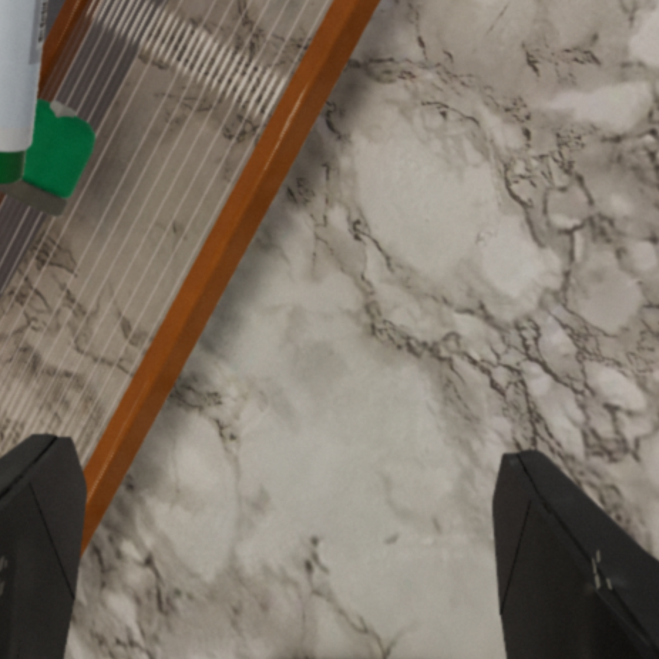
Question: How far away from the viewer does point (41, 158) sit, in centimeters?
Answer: 54.3

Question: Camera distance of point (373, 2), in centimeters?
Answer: 49.3

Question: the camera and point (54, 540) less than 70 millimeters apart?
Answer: No

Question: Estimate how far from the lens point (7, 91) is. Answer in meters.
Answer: 0.171

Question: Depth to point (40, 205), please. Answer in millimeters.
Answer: 549

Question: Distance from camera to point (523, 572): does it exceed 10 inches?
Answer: No

